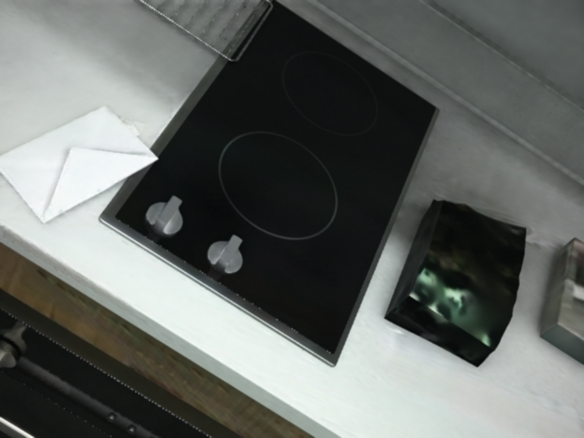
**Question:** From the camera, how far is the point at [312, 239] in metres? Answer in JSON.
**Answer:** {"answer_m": 1.084}

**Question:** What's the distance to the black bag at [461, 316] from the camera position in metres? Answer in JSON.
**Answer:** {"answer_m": 1.053}

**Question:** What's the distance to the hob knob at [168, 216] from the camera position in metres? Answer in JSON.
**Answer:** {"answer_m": 0.983}

